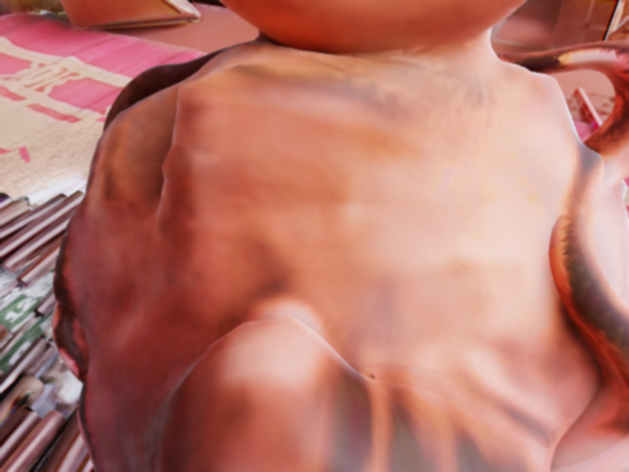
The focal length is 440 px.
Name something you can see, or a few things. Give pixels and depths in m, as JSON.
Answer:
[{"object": "chisel", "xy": [5, 215], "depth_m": 0.463}]

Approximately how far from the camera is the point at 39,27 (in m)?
0.995

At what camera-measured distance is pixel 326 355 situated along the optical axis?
0.043 metres

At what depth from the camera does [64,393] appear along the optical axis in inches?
12.93

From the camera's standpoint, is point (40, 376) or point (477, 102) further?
point (40, 376)

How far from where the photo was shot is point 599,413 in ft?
0.161

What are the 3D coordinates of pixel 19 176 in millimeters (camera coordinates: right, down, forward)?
(-374, -75, 558)

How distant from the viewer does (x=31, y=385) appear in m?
0.315

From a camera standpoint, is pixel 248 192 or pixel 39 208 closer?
pixel 248 192

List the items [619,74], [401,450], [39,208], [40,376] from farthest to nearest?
[39,208], [40,376], [619,74], [401,450]

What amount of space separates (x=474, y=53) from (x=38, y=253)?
0.482m

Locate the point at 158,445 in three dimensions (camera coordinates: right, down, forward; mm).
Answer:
(-15, 20, 43)

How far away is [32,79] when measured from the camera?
2.602ft

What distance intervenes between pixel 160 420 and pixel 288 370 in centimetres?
1.7

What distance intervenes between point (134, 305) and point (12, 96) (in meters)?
0.880

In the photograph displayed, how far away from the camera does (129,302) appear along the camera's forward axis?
0.060 m

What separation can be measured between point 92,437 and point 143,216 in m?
0.034

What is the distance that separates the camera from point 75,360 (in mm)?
66
